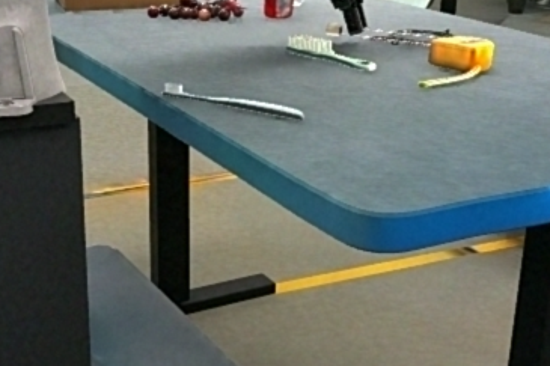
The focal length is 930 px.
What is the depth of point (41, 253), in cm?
102.8
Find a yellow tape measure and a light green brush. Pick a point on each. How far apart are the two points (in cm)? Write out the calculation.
Yellow tape measure: pixel (446, 50), depth ≈ 124.0 cm
Light green brush: pixel (299, 42), depth ≈ 131.6 cm
Gap across the image ≈ 19.5 cm
Depth gap = 131.6 - 124.0 = 7.6 cm
Straight-line distance = sqrt(gap across the image^2 + depth gap^2) = sqrt(19.5^2 + 7.6^2) = 20.9 cm
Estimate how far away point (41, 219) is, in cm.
101.5
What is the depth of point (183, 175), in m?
2.06
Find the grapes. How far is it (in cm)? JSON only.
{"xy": [201, 12], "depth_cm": 154.5}
